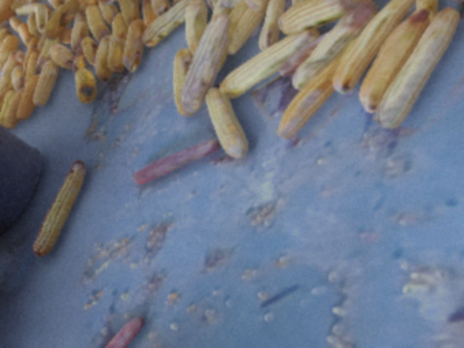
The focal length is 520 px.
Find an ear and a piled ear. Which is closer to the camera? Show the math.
Ear: pixel (227, 131), depth ≈ 86.8 cm
Piled ear: pixel (191, 93), depth ≈ 97.3 cm
Depths: 86.8 < 97.3
Answer: ear
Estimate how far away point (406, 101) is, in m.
0.702
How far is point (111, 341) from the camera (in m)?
0.804
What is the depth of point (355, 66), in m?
0.786
